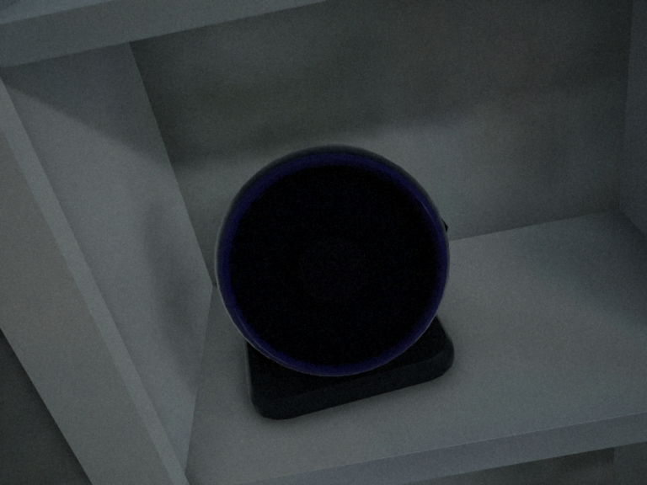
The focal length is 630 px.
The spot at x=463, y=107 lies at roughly 55.9cm from the camera.
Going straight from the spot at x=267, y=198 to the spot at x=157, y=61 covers 17.7cm.
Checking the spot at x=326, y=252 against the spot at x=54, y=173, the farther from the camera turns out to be the spot at x=326, y=252.
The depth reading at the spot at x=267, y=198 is 43.6cm.
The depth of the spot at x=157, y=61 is 52.2cm.
